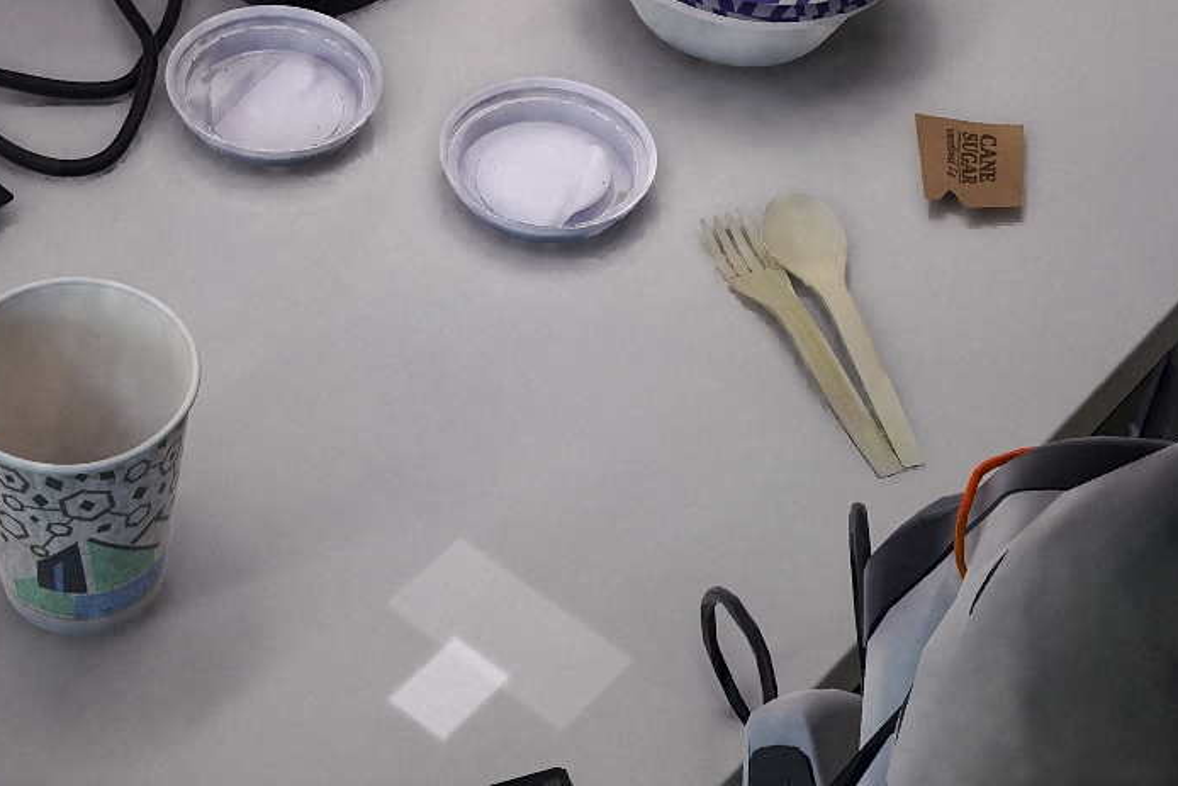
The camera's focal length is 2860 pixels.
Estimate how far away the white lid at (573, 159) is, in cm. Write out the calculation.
True size ≈ 9.3 cm
Edges: (439, 159), (656, 159)
Size in pixels = 656 - 439 = 217 px
Distance = focal length * true size / size in pixels = 2860 * 9.3 / 217 = 122.6 cm
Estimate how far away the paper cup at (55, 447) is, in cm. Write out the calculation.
True size ≈ 13.0 cm
Edges: (23, 617), (88, 276)
Size in pixels = sqrt((88 - 23)^2 + (617 - 276)^2) = 347 px
Distance = focal length * true size / size in pixels = 2860 * 13.0 / 347 = 107.1 cm
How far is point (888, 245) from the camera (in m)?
1.233
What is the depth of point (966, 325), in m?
1.205
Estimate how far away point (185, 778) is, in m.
1.012
